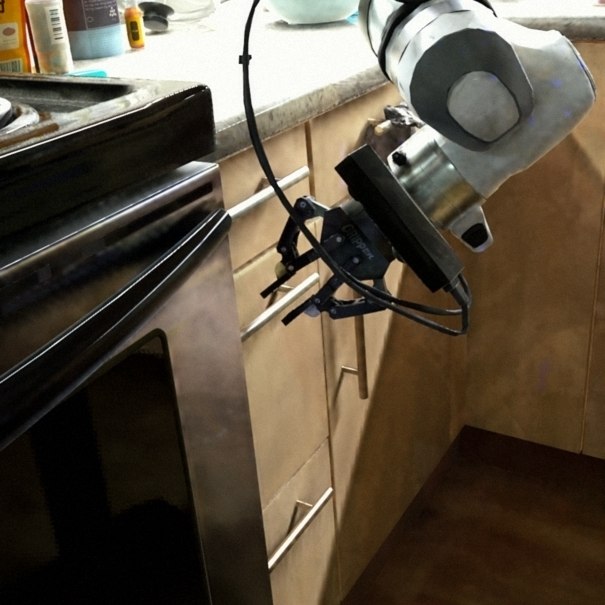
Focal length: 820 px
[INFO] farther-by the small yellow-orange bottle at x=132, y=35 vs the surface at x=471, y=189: 41 cm
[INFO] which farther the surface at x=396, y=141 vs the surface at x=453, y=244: the surface at x=453, y=244
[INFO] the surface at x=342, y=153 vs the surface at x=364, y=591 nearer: the surface at x=342, y=153
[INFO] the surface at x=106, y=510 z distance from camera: 52 cm
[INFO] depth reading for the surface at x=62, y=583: 50 cm
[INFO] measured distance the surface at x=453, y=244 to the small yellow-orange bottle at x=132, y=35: 60 cm
